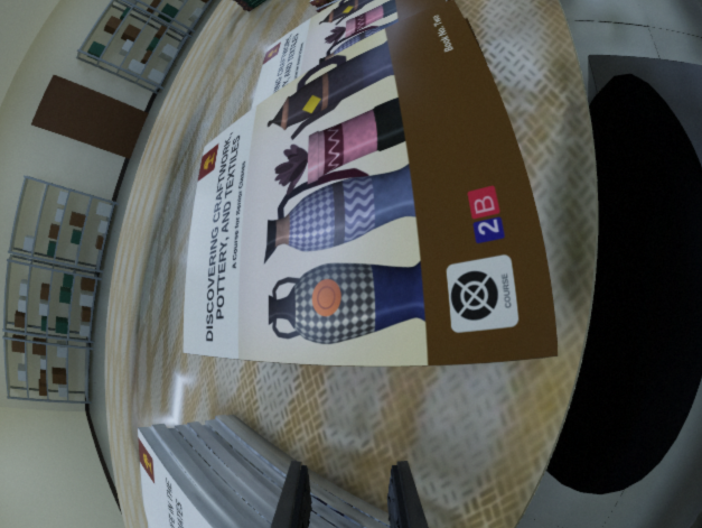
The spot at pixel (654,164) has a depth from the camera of 19.2 cm.
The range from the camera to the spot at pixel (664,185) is 18.1 cm.
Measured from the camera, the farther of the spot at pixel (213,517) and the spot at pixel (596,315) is the spot at pixel (596,315).
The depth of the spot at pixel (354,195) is 16.0 cm.
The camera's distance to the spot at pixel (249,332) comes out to 19.1 cm.
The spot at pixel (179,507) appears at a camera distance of 16.7 cm.
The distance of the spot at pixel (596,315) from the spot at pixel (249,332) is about 40.8 cm.
